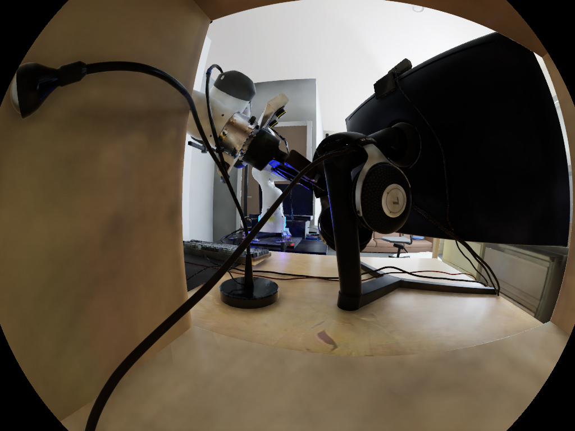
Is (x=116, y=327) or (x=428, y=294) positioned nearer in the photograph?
(x=116, y=327)

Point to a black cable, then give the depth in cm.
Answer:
(234, 256), 15.7 cm

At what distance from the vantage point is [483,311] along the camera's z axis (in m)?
0.249

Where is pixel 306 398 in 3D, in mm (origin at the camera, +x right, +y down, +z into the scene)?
(17, 163, 139)

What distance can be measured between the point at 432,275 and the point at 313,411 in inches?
21.06

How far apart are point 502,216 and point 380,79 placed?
43.5 centimetres

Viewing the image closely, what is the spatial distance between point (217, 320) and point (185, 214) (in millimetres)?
1415

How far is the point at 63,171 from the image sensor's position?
0.087 m

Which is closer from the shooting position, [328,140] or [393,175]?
[393,175]

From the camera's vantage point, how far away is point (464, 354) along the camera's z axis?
15.0 centimetres

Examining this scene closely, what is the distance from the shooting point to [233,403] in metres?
0.128

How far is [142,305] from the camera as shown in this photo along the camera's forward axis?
0.165 meters

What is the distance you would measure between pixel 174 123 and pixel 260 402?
296mm

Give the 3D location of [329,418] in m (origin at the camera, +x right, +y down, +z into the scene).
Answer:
(0.034, 0.165, 0.113)

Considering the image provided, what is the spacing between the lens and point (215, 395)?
133 mm

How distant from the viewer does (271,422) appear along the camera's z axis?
110 mm

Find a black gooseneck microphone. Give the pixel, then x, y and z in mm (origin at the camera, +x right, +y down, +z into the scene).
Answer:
(119, 67), at (-108, -96, 81)

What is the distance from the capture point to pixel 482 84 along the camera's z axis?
20.6cm

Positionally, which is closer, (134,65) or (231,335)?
(134,65)
